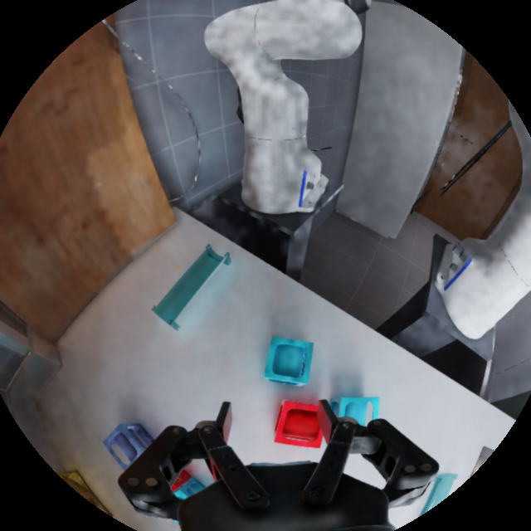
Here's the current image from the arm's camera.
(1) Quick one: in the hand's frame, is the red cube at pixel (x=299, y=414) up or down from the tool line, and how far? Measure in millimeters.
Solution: Down 28 millimeters.
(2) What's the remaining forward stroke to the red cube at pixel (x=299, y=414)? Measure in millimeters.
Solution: Approximately 28 millimeters.
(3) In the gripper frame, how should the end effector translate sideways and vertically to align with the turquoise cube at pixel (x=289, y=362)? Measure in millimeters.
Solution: Right 17 millimeters and up 22 millimeters.
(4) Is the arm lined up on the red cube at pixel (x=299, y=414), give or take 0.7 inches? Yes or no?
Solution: No.
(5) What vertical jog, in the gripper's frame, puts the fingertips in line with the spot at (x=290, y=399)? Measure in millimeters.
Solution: Down 32 millimeters.
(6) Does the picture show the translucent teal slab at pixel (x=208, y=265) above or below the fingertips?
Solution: Above.
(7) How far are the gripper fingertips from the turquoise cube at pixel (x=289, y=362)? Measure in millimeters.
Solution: Approximately 59 millimeters.
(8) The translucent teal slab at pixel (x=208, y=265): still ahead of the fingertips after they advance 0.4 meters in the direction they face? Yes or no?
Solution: No.
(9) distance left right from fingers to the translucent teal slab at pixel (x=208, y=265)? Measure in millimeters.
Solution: Left 98 millimeters.
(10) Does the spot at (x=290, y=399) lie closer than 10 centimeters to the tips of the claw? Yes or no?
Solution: Yes.
